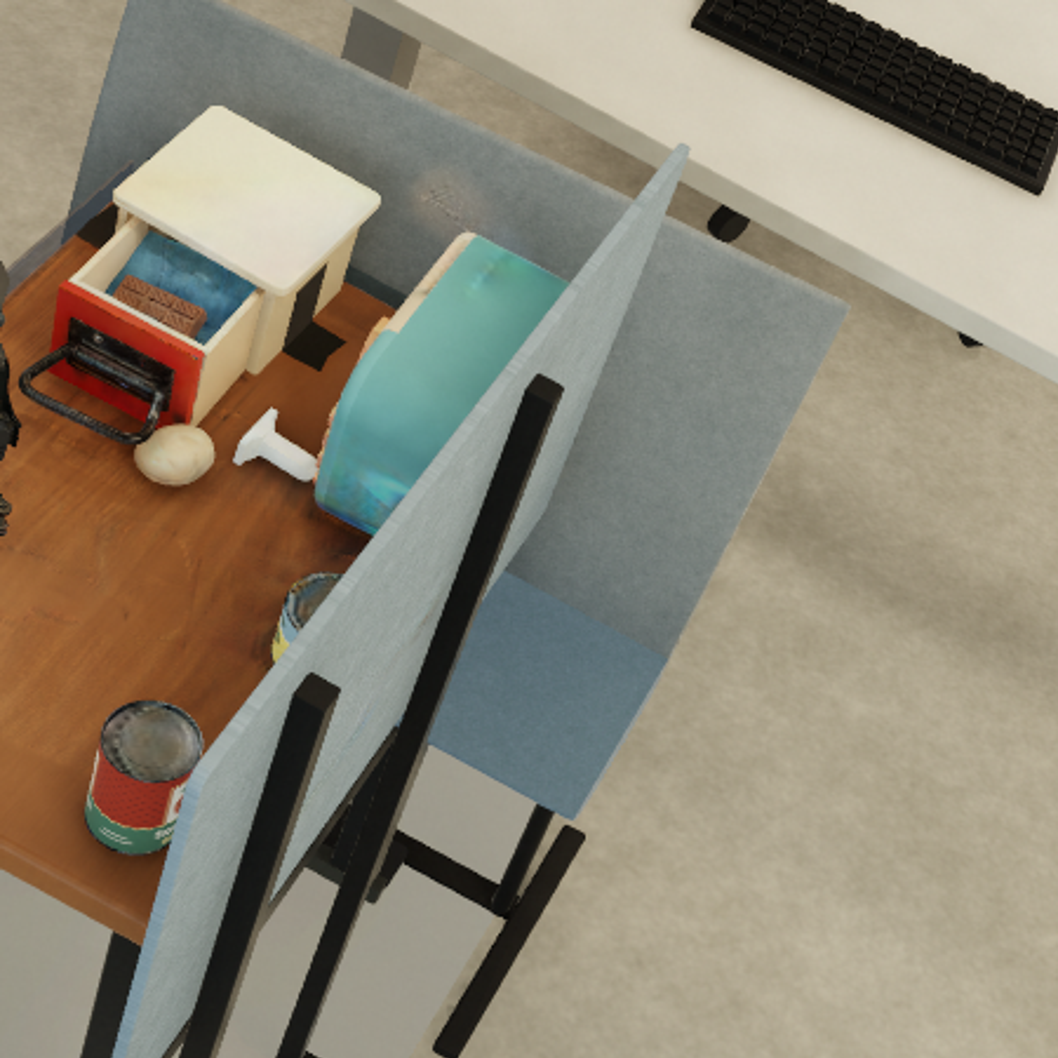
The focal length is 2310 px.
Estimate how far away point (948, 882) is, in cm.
252.5
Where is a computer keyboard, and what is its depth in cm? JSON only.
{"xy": [779, 36], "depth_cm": 214.1}
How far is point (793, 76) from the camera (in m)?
2.14
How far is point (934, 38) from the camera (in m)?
2.27
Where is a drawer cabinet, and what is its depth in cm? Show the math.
Pixel: (191, 184)
Opposite edges: (153, 156), (332, 298)
Apparent span = sqrt((332 - 153)**2 + (298 - 156)**2) = 228 px
Actual span ~ 17.7 cm
Distance = focal length * actual span / apparent span = 2310 * 17.7 / 228 = 179.3 cm
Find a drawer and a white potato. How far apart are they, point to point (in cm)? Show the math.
Drawer: at (95, 356), depth ~ 164.3 cm
White potato: at (177, 443), depth ~ 163.3 cm
Gap across the image ~ 8.7 cm
Depth gap = 164.3 - 163.3 = 1.0 cm
Distance = sqrt(gap across the image**2 + depth gap**2) = sqrt(8.7**2 + 1.0**2) = 8.8 cm
